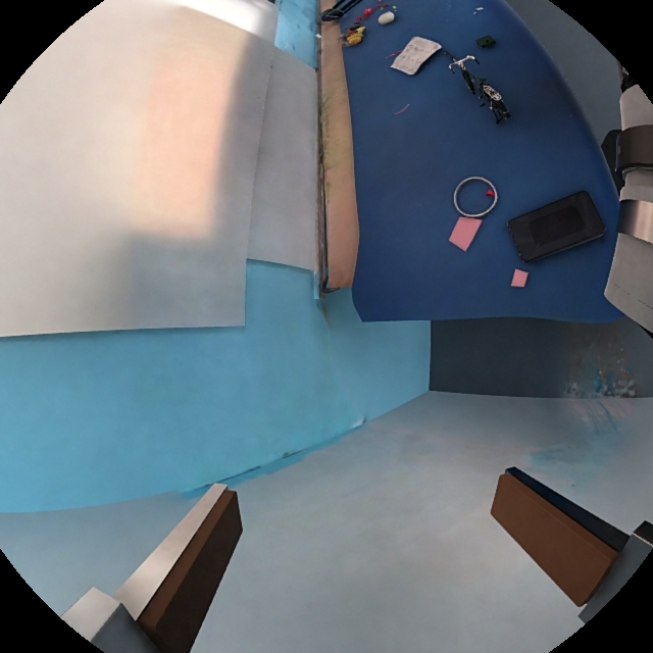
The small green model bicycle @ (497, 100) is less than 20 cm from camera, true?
No.
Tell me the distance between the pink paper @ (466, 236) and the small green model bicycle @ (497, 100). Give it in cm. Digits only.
27
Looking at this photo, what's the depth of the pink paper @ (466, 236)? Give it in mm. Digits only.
422
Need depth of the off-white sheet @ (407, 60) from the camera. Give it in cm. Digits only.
44
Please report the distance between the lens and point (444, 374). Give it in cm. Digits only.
120
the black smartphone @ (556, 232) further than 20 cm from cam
Yes.
